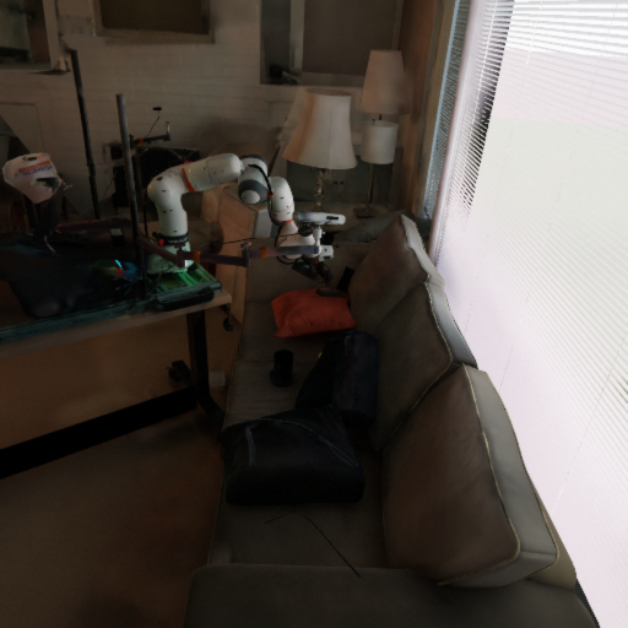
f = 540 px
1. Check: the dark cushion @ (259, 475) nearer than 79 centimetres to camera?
No
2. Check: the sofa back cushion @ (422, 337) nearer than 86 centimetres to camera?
No
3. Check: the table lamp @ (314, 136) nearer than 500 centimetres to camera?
Yes
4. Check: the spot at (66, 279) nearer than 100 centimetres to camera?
No
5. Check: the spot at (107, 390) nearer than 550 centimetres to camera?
Yes
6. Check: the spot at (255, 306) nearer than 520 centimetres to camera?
Yes
